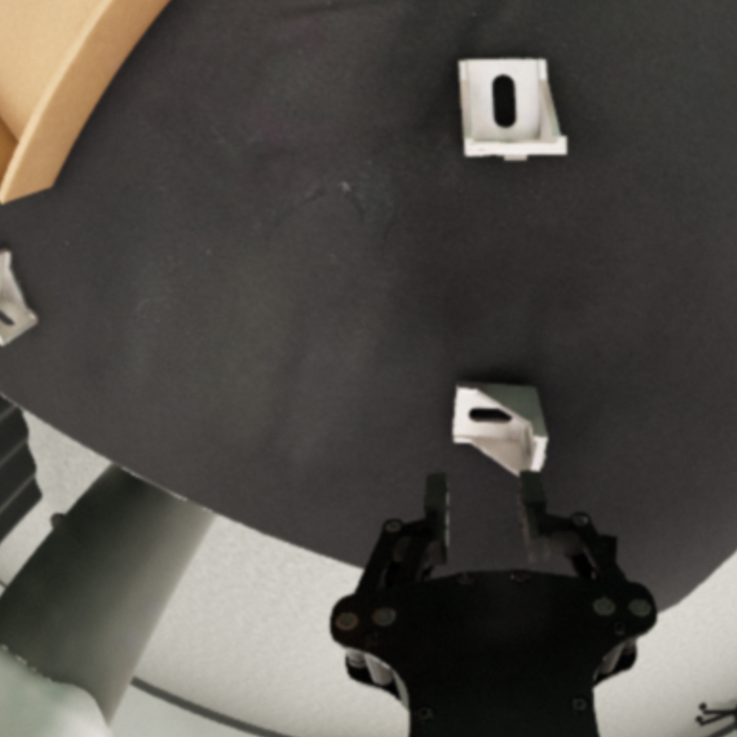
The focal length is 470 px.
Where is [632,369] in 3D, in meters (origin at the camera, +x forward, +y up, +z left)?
(0.207, -0.001, -0.132)

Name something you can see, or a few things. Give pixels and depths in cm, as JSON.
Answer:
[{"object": "metal angle bracket", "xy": [524, 438], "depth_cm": 21.9}, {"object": "brown cardboard box", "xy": [67, 23], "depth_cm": 16.7}]

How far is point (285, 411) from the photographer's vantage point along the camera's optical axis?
255 mm

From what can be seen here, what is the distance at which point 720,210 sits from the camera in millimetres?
160

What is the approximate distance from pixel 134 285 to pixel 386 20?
18.4 cm

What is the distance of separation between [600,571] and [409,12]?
0.218m

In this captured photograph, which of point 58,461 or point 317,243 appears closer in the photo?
point 317,243

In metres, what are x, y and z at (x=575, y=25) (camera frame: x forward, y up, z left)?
(0.140, 0.142, -0.078)

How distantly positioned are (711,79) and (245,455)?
1.047 feet

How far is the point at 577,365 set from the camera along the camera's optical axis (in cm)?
21.2

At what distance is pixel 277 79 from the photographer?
174 mm

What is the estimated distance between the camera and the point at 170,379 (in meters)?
0.261

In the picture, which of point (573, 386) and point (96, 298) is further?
point (96, 298)

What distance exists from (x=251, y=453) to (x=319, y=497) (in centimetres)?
5.0

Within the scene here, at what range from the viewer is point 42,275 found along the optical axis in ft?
0.804

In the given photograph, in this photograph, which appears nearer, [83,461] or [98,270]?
[98,270]

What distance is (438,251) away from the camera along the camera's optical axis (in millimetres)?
199

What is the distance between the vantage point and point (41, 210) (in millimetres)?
224
